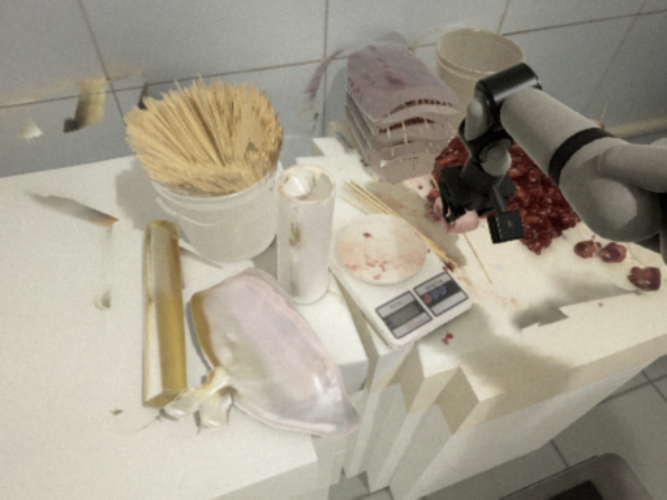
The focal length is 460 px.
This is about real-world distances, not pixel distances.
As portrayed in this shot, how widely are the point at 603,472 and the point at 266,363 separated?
3.266 feet

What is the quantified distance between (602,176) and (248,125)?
19.72 inches

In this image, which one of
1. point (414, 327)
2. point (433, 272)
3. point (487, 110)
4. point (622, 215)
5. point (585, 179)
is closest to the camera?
point (622, 215)

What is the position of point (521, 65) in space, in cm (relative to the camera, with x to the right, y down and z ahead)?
(21.6, -21.1, 52.3)

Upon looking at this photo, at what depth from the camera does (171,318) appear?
63.2cm

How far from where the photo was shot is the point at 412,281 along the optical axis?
0.725 metres

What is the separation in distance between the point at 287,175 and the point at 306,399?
27.8 centimetres

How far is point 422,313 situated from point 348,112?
51.7cm

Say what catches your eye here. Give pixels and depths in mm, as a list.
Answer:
- bucket (206,229): 680 mm
- meat skewer (463,228): 748 mm
- white kitchen scale (387,272): 714 mm

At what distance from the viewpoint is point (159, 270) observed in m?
0.677

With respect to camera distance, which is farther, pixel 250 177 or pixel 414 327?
pixel 414 327

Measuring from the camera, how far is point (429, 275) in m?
0.735

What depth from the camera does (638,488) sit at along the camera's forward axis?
1091mm

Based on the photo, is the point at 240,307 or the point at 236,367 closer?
the point at 236,367

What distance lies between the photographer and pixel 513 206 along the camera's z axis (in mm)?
833

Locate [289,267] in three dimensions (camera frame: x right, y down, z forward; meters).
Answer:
(-0.062, 0.025, 0.652)

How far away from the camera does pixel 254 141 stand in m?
0.707

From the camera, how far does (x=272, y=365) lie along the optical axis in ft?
1.909
